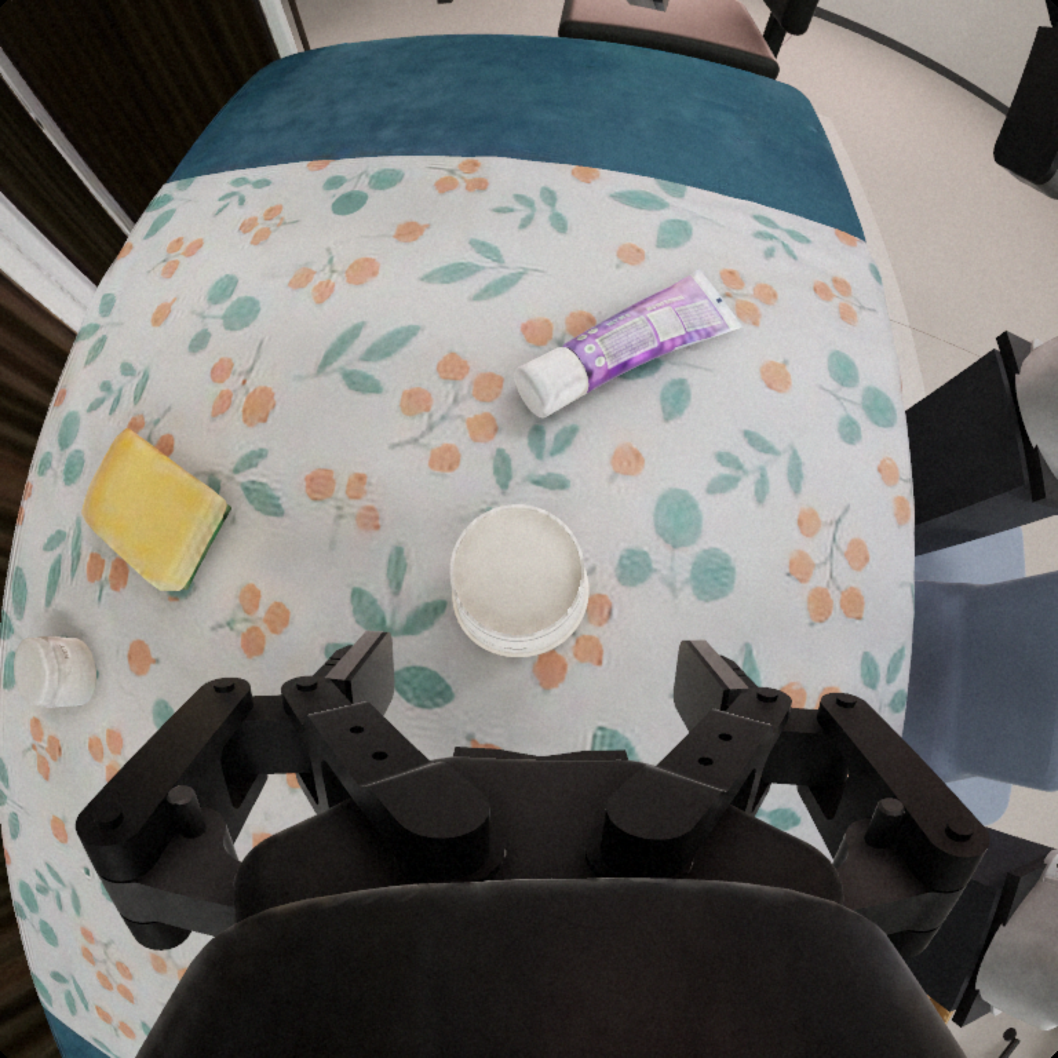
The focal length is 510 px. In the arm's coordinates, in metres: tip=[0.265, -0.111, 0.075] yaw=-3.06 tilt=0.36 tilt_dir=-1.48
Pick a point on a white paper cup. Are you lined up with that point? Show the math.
White paper cup: at (524, 576)
Spot straight below the gripper: (531, 650)
Offset right in the picture ≈ -0.005 m
Offset up in the picture ≈ 0.030 m
Picture right, in the arm's axes = (cos(yaw), sin(yaw)) = (cos(-3.06), sin(-3.06)) = (-0.997, -0.082)
Picture up, in the arm's axes = (-sin(yaw), cos(yaw)) = (0.082, -0.997)
Move = offset right × picture right + offset up × picture up = -0.005 × (-0.997, -0.082) + 0.030 × (0.082, -0.997) = (0.007, -0.029) m
New position = tip + move = (0.265, -0.111) + (0.007, -0.029) = (0.272, -0.140) m
Length of the move = √(0.007² + (-0.029)²) = 0.030 m
Lined up (within 0.02 m)? 0.030 ≥ 0.02, so no
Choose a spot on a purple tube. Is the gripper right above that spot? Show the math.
Purple tube: at (659, 329)
Spot straight below the gripper: (531, 650)
Offset right in the picture ≈ 0.073 m
Offset up in the picture ≈ 0.188 m
Picture right, in the arm's axes = (cos(yaw), sin(yaw)) = (cos(-3.06), sin(-3.06)) = (-0.997, -0.082)
Picture up, in the arm's axes = (-sin(yaw), cos(yaw)) = (0.082, -0.997)
Move = offset right × picture right + offset up × picture up = 0.073 × (-0.997, -0.082) + 0.188 × (0.082, -0.997) = (-0.057, -0.193) m
New position = tip + move = (0.265, -0.111) + (-0.057, -0.193) = (0.208, -0.304) m
Length of the move = √((-0.057)² + (-0.193)²) = 0.201 m
Lined up (within 0.02 m)? 0.201 ≥ 0.02, so no
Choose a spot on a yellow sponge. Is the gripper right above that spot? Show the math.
Yellow sponge: at (132, 500)
Spot straight below the gripper: (531, 650)
Offset right in the picture ≈ -0.259 m
Offset up in the picture ≈ 0.073 m
Picture right, in the arm's axes = (cos(yaw), sin(yaw)) = (cos(-3.06), sin(-3.06)) = (-0.997, -0.082)
Picture up, in the arm's axes = (-sin(yaw), cos(yaw)) = (0.082, -0.997)
Move = offset right × picture right + offset up × picture up = -0.259 × (-0.997, -0.082) + 0.073 × (0.082, -0.997) = (0.264, -0.052) m
New position = tip + move = (0.265, -0.111) + (0.264, -0.052) = (0.529, -0.163) m
Length of the move = √(0.264² + (-0.052)²) = 0.269 m
Lined up (within 0.02 m)? 0.269 ≥ 0.02, so no
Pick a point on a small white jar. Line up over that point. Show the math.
Small white jar: at (69, 690)
Spot straight below the gripper: (531, 650)
Offset right in the picture ≈ -0.311 m
Offset up in the picture ≈ -0.059 m
Picture right, in the arm's axes = (cos(yaw), sin(yaw)) = (cos(-3.06), sin(-3.06)) = (-0.997, -0.082)
Picture up, in the arm's axes = (-sin(yaw), cos(yaw)) = (0.082, -0.997)
Move = offset right × picture right + offset up × picture up = -0.311 × (-0.997, -0.082) + (-0.059) × (0.082, -0.997) = (0.305, 0.084) m
New position = tip + move = (0.265, -0.111) + (0.305, 0.084) = (0.570, -0.027) m
Length of the move = √(0.305² + 0.084²) = 0.316 m
Lined up before the move (within 0.02 m)? 0.316 ≥ 0.02, so no
